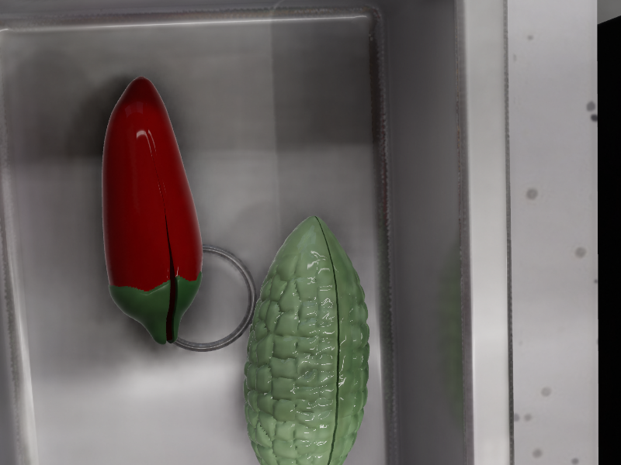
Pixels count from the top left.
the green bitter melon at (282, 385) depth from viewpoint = 233 mm
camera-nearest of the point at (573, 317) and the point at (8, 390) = the point at (573, 317)
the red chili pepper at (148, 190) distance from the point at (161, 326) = 45 mm
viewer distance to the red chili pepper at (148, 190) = 231 mm
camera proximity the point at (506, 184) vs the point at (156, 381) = the point at (506, 184)
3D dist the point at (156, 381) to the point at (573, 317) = 147 mm
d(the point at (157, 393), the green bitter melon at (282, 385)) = 61 mm
